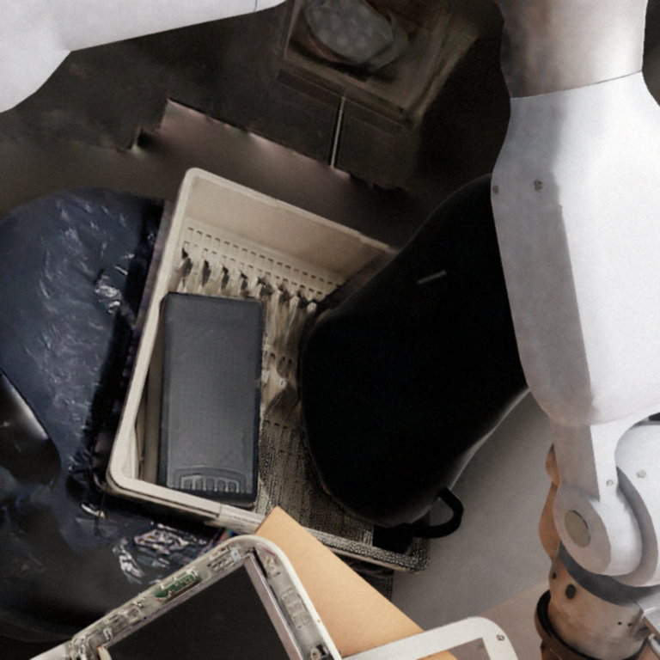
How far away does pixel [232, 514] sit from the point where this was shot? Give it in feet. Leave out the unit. 3.8
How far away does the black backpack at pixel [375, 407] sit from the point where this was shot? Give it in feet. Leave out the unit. 3.9
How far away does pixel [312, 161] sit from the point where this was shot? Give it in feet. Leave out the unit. 7.4
